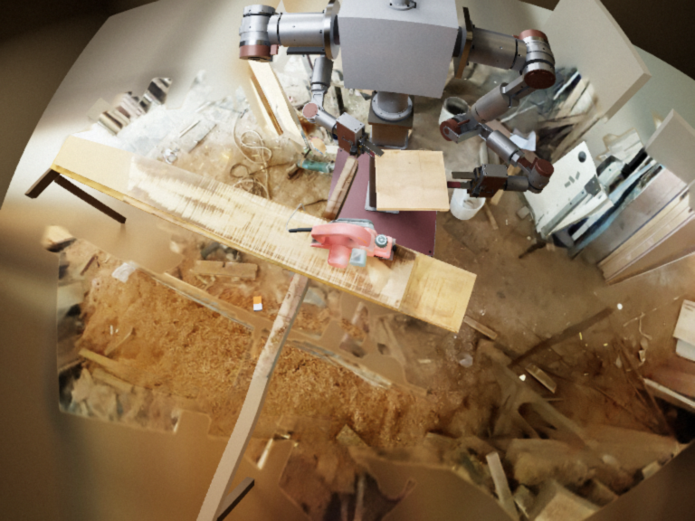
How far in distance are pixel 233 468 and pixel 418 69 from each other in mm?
1354

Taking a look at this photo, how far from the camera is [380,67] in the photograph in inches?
30.75

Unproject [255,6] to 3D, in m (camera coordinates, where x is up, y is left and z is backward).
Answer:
(0.692, 0.251, -0.701)

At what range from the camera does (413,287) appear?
3.494 feet

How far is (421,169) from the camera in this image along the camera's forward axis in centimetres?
99.0

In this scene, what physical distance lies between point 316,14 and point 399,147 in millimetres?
580

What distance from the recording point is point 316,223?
112.0 cm

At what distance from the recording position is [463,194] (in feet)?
6.617

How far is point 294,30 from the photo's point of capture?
72.1cm

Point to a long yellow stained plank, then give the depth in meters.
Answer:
[195, 194], 1.183 meters

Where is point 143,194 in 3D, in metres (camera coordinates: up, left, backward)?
(0.280, 0.860, -1.204)

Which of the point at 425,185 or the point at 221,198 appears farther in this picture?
the point at 221,198

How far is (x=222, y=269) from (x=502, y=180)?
5.452ft

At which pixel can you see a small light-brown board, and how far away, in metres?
[400, 184], 0.979 metres

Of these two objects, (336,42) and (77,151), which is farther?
(77,151)

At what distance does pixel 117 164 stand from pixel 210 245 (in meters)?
0.865

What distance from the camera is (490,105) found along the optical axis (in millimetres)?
862

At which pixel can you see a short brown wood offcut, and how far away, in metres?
(224, 267), 1.976 metres

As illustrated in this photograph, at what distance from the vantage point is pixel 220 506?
93.7 cm

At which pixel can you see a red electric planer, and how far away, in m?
(337, 238), 1.029 m

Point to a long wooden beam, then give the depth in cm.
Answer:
(229,464), 94.3 cm
